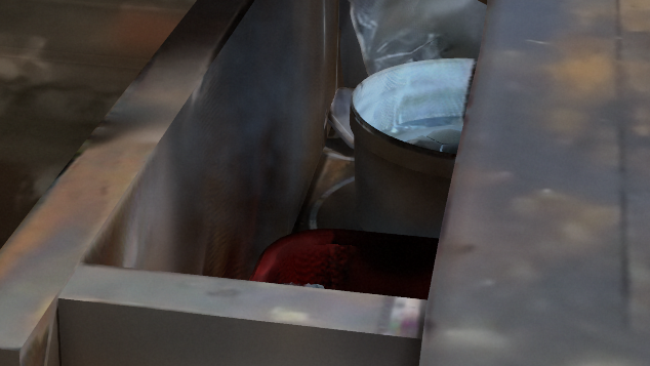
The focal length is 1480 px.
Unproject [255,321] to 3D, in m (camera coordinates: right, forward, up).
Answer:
(-0.015, 0.332, -0.031)

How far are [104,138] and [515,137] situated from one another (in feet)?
0.537

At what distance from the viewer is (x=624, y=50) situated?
0.336 meters

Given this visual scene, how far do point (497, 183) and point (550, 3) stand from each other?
108 mm

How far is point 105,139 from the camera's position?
0.418 meters

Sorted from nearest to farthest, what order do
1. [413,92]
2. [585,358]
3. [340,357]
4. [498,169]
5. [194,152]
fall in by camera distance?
1. [585,358]
2. [498,169]
3. [340,357]
4. [194,152]
5. [413,92]

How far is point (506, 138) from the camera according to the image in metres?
0.288

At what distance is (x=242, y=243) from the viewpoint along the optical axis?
1.822 feet

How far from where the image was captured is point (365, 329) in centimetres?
32.9

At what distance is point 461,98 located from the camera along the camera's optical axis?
2.336 feet

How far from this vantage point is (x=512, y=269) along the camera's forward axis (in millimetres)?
240

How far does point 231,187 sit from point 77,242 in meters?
0.166

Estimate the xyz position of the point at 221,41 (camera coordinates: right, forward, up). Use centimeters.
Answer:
(-3.4, 49.5, 4.7)

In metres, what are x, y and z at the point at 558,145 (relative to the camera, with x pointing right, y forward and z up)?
(0.045, 0.287, 0.007)

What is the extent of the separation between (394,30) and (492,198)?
0.507 m

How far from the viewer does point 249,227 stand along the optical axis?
1.857 feet

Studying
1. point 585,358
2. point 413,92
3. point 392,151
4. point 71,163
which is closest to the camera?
point 585,358

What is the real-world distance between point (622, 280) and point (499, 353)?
32mm

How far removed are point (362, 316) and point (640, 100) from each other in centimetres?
7.8

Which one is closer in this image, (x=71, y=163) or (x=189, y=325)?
(x=189, y=325)

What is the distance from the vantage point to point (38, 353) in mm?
329

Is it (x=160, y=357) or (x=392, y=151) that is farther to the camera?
(x=392, y=151)

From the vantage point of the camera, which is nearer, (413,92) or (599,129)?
(599,129)
